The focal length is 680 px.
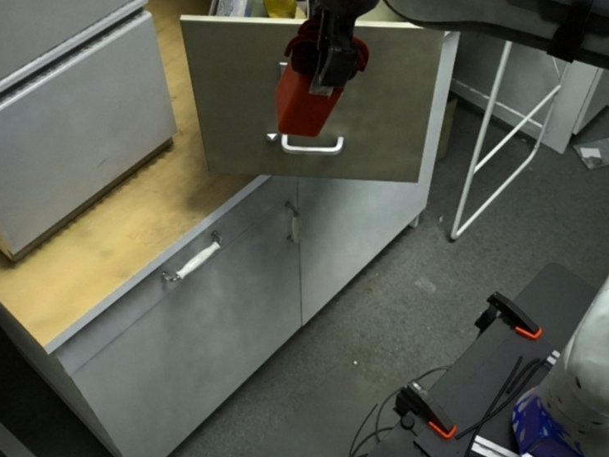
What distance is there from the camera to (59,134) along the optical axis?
107.7 cm

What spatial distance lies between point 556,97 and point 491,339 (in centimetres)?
137.0

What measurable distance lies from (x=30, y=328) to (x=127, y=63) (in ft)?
1.517

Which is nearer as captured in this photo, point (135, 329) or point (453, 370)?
point (453, 370)

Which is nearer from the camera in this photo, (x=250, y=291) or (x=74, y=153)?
(x=74, y=153)

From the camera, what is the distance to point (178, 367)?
5.034 feet

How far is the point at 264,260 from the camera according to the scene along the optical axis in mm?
1568

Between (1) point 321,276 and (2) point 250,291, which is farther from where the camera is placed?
(1) point 321,276

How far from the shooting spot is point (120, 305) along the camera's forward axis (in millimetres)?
1222

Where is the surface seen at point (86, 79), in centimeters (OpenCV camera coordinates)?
(-34.3, -23.5, 106.1)

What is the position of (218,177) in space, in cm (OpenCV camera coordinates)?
(-16.6, -9.8, 129.8)

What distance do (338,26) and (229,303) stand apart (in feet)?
3.184

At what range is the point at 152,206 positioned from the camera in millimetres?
1257

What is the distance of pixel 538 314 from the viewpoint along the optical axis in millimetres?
1241

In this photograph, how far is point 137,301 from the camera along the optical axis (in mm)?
1258

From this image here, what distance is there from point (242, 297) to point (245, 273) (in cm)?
8.4

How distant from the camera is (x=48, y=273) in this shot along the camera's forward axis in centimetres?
116.9
